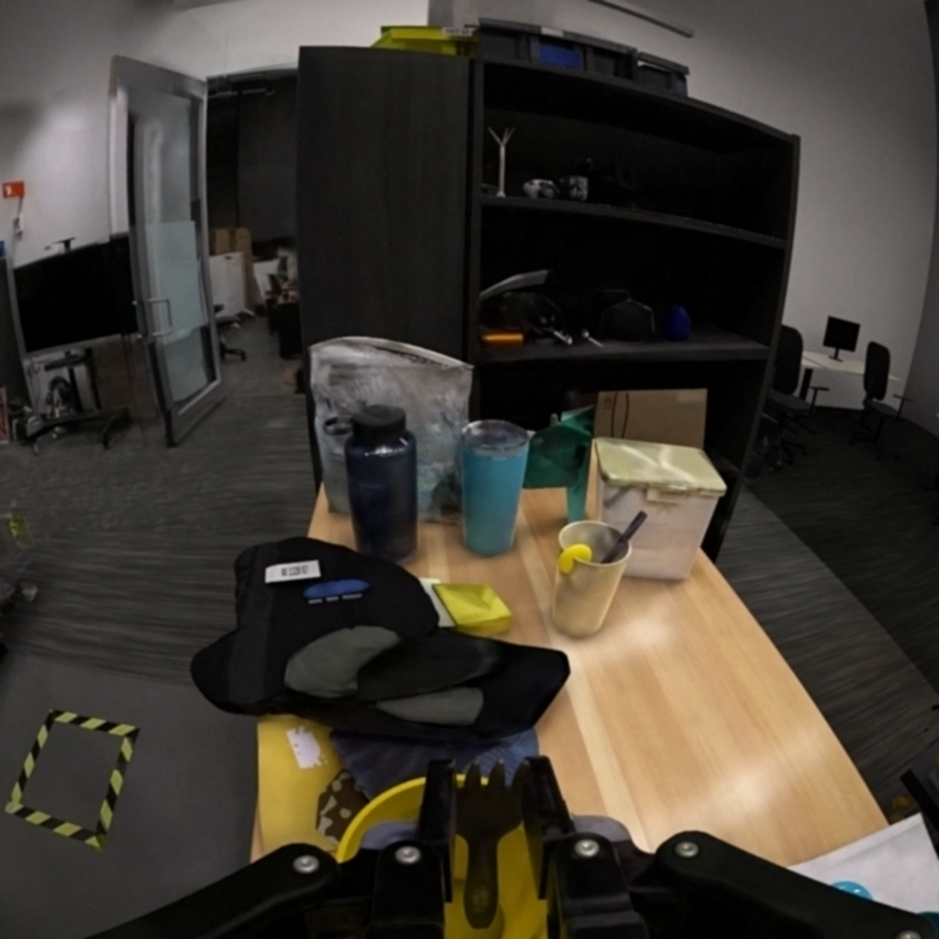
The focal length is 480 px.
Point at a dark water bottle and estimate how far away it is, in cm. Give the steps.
Location: (389, 484)
Endpoints: (348, 498), (417, 497)
Size in pixels = √((417 - 348)² + (498 - 497)²) = 69 px
Actual size ≈ 8.9 cm
Depth = focal length · actual size / size in pixels = 480 · 8.9 / 69 = 61.9 cm
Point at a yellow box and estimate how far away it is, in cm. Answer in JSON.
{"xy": [484, 616], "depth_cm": 51.8}
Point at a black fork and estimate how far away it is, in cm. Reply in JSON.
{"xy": [483, 810], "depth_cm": 12.0}
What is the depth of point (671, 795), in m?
0.340
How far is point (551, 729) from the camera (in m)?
0.416
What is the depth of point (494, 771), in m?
0.108
